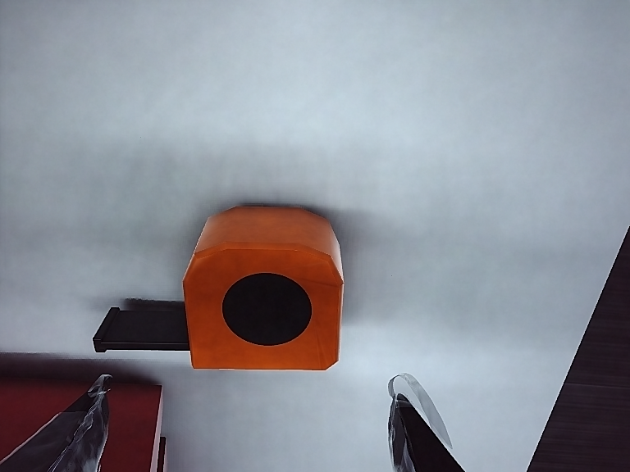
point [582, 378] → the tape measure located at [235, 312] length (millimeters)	1155
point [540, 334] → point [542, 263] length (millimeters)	31
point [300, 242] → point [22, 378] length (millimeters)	130
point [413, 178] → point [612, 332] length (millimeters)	1070
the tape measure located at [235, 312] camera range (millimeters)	146
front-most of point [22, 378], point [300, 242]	point [300, 242]
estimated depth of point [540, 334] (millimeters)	185
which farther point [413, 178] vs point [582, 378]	point [582, 378]
